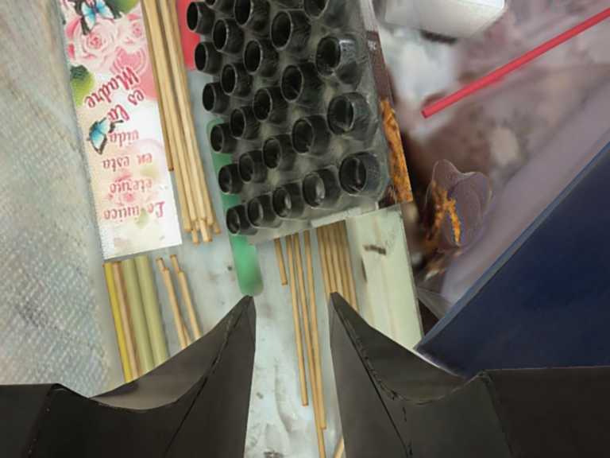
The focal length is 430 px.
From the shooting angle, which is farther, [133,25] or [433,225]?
[133,25]

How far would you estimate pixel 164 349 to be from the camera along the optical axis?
0.23 metres

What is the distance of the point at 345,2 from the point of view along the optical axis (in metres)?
0.15

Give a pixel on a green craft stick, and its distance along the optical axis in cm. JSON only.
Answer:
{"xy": [249, 286], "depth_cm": 23.1}

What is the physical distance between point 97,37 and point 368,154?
0.18m

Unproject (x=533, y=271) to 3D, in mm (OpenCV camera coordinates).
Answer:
(64, 12, 119)

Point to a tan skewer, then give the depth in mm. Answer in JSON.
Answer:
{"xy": [171, 49], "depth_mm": 224}

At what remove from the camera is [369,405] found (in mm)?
80

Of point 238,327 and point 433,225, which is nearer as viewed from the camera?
point 238,327

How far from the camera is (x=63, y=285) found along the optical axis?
7.55 inches

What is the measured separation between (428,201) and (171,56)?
15.1 cm

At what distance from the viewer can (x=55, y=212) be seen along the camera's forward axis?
197mm

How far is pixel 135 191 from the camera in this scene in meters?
0.23

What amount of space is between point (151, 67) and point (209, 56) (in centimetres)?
4.0

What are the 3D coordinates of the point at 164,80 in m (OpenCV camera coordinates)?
(-0.073, -0.077, 0.221)

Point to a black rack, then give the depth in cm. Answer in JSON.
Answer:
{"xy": [283, 126], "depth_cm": 19.3}

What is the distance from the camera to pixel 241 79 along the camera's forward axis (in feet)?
0.66

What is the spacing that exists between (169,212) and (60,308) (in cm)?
7.1

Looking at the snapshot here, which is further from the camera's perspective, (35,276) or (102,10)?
(102,10)

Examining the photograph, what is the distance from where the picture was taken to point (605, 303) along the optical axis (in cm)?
8.9

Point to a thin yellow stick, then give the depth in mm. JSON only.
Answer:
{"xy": [126, 363], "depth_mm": 224}

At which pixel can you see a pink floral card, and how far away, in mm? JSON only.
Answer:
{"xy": [106, 106], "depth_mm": 232}
